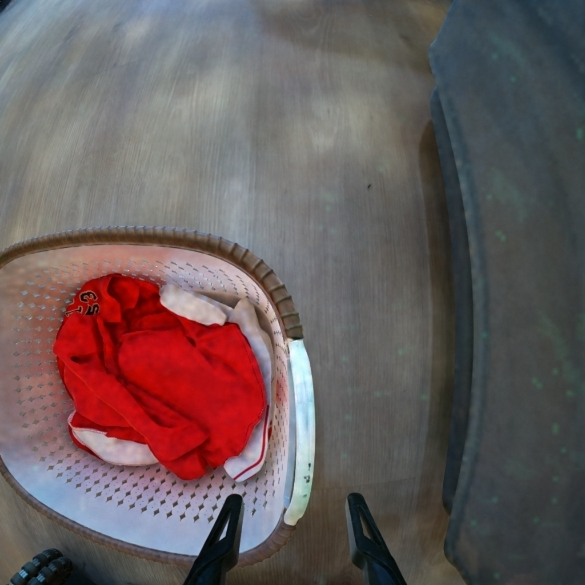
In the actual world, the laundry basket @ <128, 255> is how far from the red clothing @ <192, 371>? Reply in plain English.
It comes to 11.2 cm.

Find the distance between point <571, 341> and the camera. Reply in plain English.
Estimated at 9.8 cm.

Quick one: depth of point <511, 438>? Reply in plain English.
The depth is 13.5 cm.

